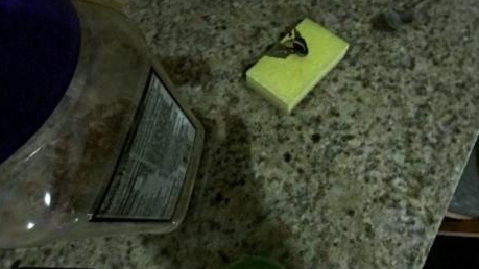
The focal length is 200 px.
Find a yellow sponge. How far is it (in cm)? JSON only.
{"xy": [292, 82], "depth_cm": 22.8}
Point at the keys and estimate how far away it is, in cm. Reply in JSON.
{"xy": [297, 46], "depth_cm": 23.6}
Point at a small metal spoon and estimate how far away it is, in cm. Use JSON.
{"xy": [392, 16], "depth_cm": 26.5}
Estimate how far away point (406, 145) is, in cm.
22.5
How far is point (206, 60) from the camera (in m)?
0.262
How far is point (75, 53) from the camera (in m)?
0.075
